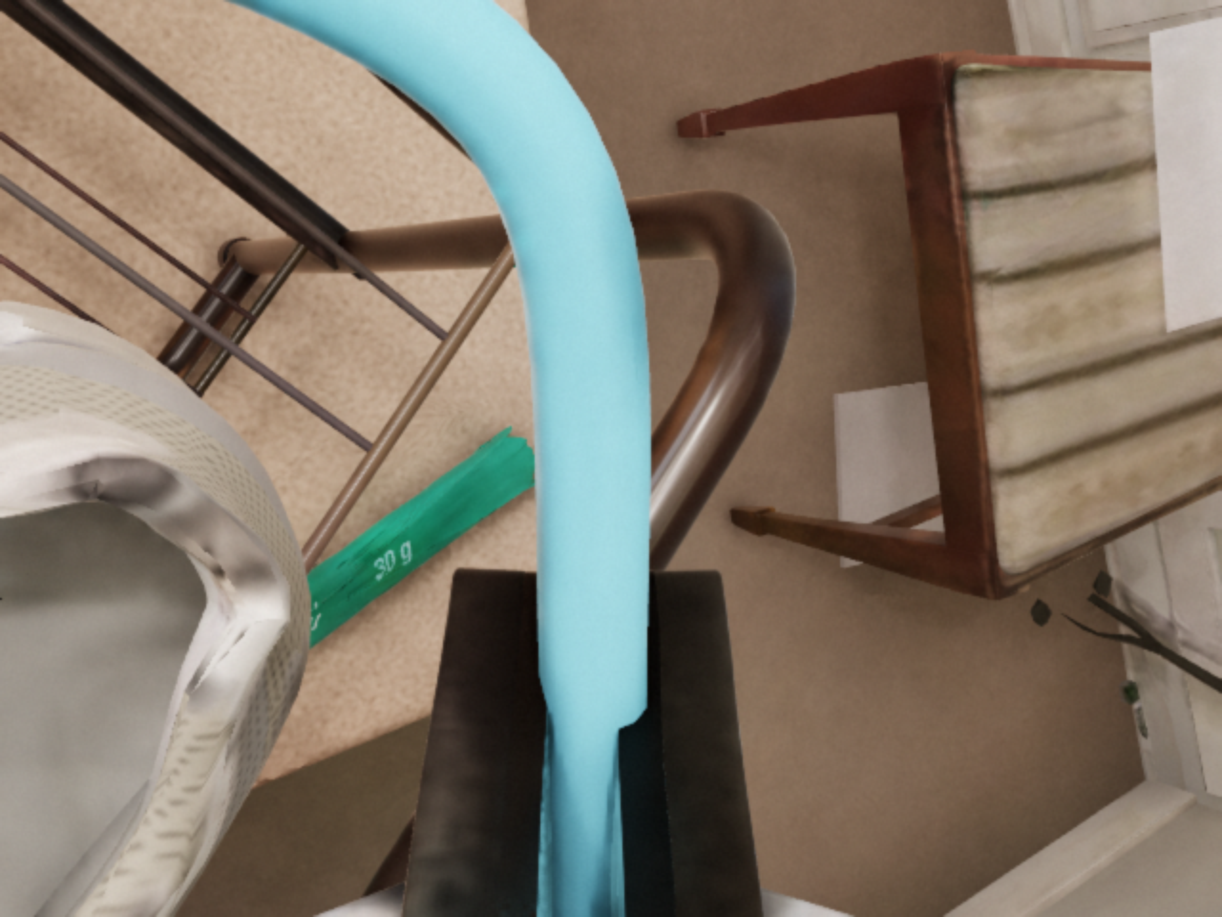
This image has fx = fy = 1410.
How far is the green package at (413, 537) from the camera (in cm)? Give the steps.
Real size ≈ 2.7 cm
Opposite edges: (393, 510), (429, 559)
Apparent size = √((429 - 393)² + (559 - 510)²) = 61 px
Distance = focal length · real size / apparent size = 1410 · 2.7 / 61 = 62.4 cm
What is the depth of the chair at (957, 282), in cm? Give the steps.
Real size ≈ 50.3 cm
Opposite edges: (926, 55), (1001, 599)
Apparent size = √((1001 - 926)² + (599 - 55)²) = 549 px
Distance = focal length · real size / apparent size = 1410 · 50.3 / 549 = 129.2 cm
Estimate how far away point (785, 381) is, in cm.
171.8
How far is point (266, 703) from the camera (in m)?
0.218
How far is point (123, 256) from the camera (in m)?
0.576
